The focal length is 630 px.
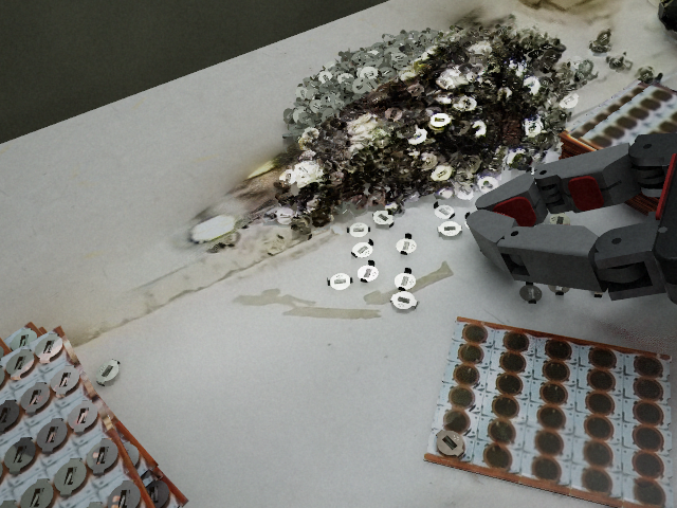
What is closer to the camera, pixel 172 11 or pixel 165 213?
pixel 165 213

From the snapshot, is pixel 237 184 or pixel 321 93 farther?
pixel 321 93

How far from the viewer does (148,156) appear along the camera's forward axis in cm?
65.8

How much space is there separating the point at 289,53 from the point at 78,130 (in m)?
0.257

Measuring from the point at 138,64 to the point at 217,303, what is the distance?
134.9cm

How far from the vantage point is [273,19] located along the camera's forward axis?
5.872ft

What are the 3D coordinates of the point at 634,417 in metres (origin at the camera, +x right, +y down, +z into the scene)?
(0.197, 0.109, 0.417)

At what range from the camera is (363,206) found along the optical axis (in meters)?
0.565

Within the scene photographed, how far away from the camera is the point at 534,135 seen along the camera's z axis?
60.0 centimetres

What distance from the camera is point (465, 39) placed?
696mm

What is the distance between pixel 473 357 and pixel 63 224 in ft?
1.303

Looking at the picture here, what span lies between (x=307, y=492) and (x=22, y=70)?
1.487 metres

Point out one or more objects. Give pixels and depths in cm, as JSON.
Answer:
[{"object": "empty circuit board", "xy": [578, 132], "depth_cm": 55.9}]

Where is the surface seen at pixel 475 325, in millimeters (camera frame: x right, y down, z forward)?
(104, 54, 478)

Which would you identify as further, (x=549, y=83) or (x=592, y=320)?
(x=549, y=83)

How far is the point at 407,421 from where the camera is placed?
43.4 centimetres

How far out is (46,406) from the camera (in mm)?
379

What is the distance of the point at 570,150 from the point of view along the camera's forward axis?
55.7 cm
